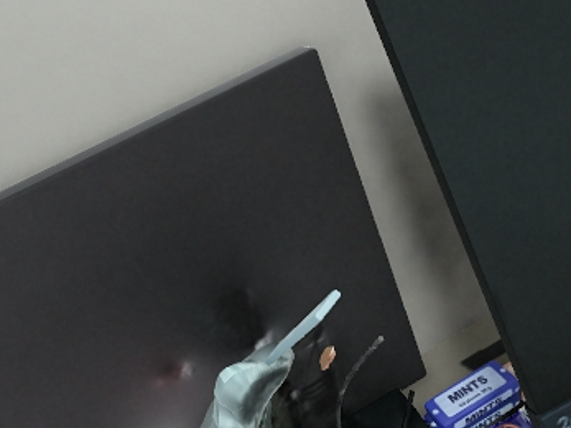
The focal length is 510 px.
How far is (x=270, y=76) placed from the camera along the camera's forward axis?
390 millimetres

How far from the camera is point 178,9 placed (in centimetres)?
38.5

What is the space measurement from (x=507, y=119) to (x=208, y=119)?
20.7cm

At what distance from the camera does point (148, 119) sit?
0.406m

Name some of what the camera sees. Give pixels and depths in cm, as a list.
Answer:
- black rectangular box [376,418]: 51.1 cm
- blue mint tin [476,390]: 48.6 cm

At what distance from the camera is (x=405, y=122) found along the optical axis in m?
0.483

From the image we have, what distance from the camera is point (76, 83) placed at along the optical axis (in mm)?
380

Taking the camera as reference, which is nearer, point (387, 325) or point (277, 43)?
point (277, 43)

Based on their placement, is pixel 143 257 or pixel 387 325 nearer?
pixel 143 257

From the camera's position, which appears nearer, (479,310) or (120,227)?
(120,227)

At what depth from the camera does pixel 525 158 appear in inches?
11.87

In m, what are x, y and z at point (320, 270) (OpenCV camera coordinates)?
(0.032, 0.052, 0.468)

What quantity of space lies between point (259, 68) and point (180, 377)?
0.913 ft

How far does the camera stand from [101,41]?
1.234ft

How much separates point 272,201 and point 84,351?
0.651 ft

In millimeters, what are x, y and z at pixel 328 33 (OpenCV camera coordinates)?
(36, -150, 429)

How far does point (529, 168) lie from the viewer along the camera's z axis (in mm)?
302

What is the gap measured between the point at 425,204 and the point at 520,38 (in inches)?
9.73
